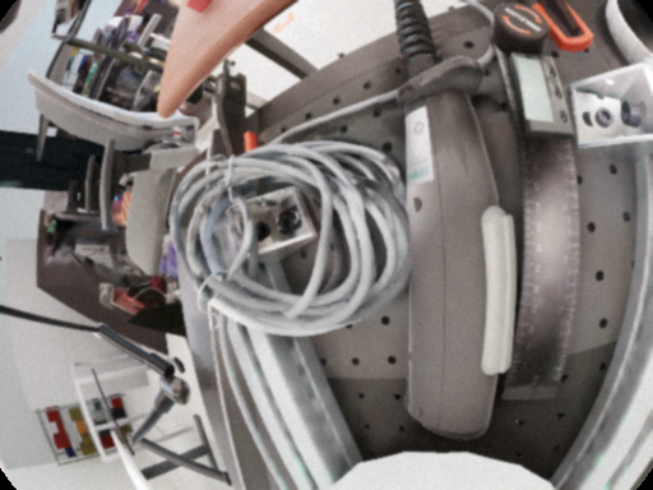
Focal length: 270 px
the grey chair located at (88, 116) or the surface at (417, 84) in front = The surface at (417, 84)
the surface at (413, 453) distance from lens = 9.9 cm
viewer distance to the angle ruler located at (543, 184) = 10.1 cm
